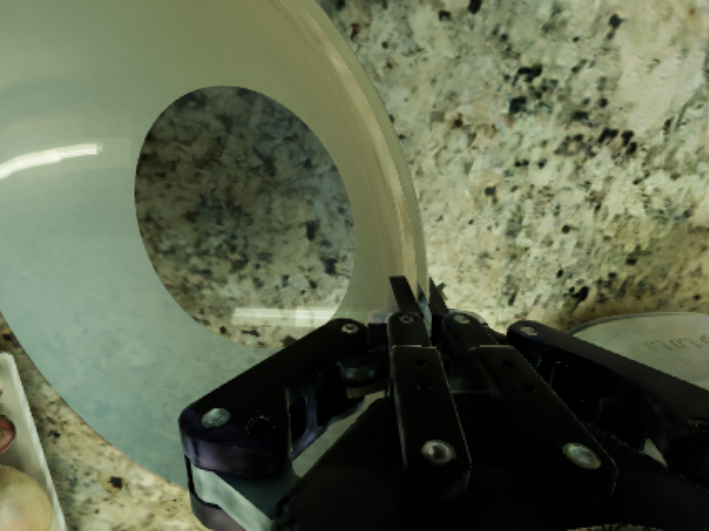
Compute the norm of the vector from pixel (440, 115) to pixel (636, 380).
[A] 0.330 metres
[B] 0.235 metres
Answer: [B] 0.235 metres
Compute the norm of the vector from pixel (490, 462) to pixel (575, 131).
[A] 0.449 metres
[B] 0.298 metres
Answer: [B] 0.298 metres
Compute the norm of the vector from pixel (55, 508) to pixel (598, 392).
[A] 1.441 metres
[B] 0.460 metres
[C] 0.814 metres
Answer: [B] 0.460 metres
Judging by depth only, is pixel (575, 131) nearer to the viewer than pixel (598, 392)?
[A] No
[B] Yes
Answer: [A] No
